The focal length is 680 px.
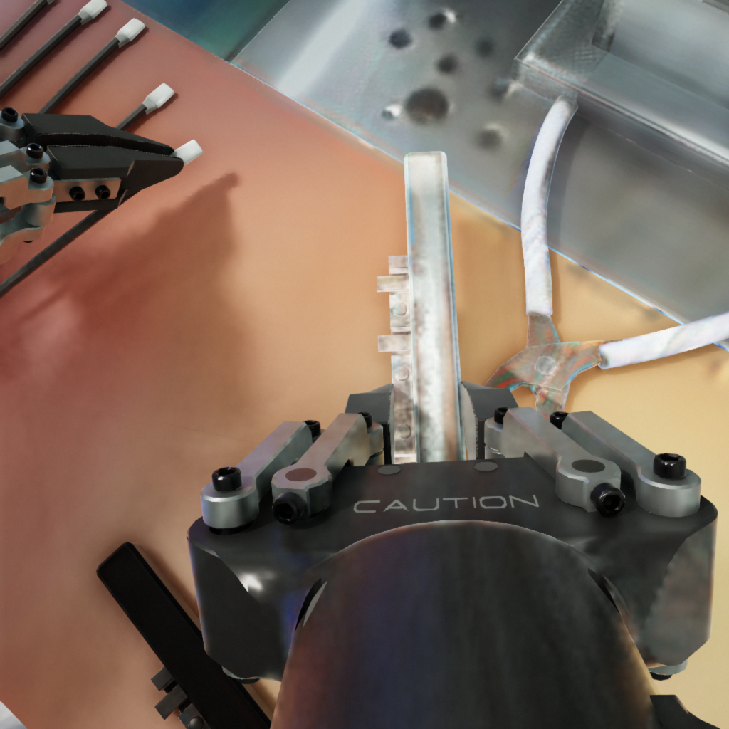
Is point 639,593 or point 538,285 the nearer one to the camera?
point 639,593

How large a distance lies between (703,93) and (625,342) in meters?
0.120

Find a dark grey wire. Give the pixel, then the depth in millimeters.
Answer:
(31, 10), 347 millimeters

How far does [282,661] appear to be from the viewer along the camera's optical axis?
107 millimetres

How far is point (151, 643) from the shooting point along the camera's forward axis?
0.762 ft

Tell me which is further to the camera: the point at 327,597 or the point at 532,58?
the point at 532,58

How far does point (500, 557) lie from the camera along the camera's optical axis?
8.3cm

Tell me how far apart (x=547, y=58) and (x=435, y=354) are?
16.4 centimetres

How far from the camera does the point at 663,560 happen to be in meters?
0.105

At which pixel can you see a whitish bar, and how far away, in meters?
(420, 421), 0.221 meters

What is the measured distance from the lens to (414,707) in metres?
0.061

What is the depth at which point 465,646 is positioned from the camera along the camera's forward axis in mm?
67

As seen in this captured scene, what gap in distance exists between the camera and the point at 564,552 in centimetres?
9.2

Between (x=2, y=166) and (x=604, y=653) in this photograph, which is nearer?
(x=604, y=653)

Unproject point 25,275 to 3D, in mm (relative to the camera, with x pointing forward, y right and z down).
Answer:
(281, -141, -37)

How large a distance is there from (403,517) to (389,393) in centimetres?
8.1

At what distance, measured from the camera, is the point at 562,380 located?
0.837 ft

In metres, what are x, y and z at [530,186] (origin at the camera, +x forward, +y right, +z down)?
(0.284, 0.069, -0.074)

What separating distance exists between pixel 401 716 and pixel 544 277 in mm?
229
